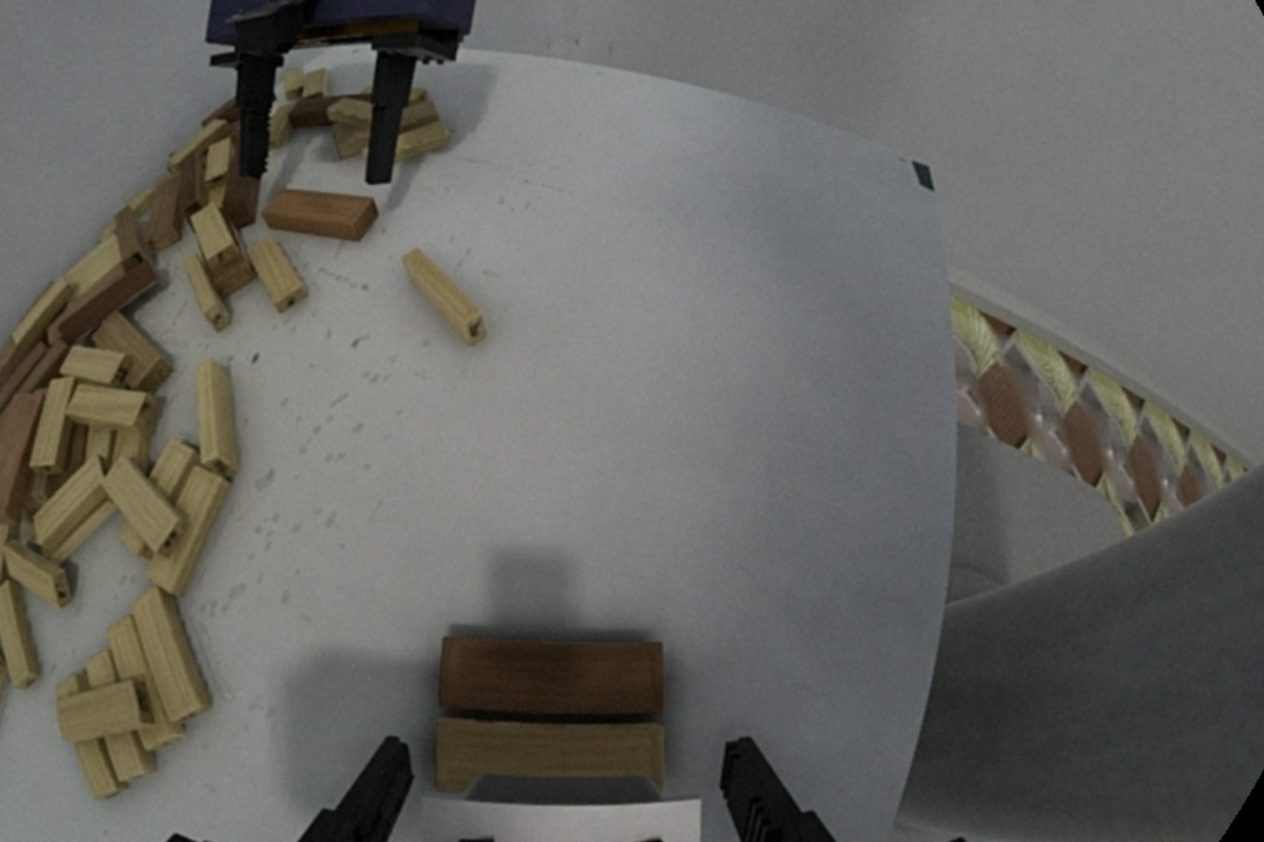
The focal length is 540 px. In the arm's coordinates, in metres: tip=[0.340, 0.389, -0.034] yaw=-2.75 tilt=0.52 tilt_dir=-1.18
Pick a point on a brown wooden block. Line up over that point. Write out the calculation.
Brown wooden block: pixel (499, 684)
Where the gripper would land: (569, 764)
Gap right in the picture ~ -0.021 m
Gap up in the picture ~ 0.024 m
Picture right, in the arm's axes = (cos(yaw), sin(yaw)) = (cos(-2.75), sin(-2.75)) = (-0.924, -0.382)
Picture up, in the arm's axes = (-sin(yaw), cos(yaw)) = (0.382, -0.924)
Move = gap right * picture right + gap up * picture up = -0.021 * (-0.924, -0.382) + 0.024 * (0.382, -0.924) = (0.029, -0.014) m
New position = tip + move = (0.340, 0.389) + (0.029, -0.014) = (0.369, 0.375) m
Distance to move = sqrt(0.029**2 + (-0.014)**2) = 0.032 m
Lined up before moving (within 0.02 m)? 0.032 >= 0.02, so no
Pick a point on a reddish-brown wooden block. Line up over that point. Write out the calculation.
Reddish-brown wooden block: pixel (317, 215)
Where the gripper would land: (569, 764)
Gap right in the picture ~ -0.131 m
Gap up in the picture ~ 0.231 m
Picture right, in the arm's axes = (cos(yaw), sin(yaw)) = (cos(-2.75), sin(-2.75)) = (-0.924, -0.382)
Picture up, in the arm's axes = (-sin(yaw), cos(yaw)) = (0.382, -0.924)
Move = gap right * picture right + gap up * picture up = -0.131 * (-0.924, -0.382) + 0.231 * (0.382, -0.924) = (0.209, -0.163) m
New position = tip + move = (0.340, 0.389) + (0.209, -0.163) = (0.549, 0.226) m
Distance to move = sqrt(0.209**2 + (-0.163)**2) = 0.265 m
Lined up before moving (within 0.02 m)? 0.265 >= 0.02, so no
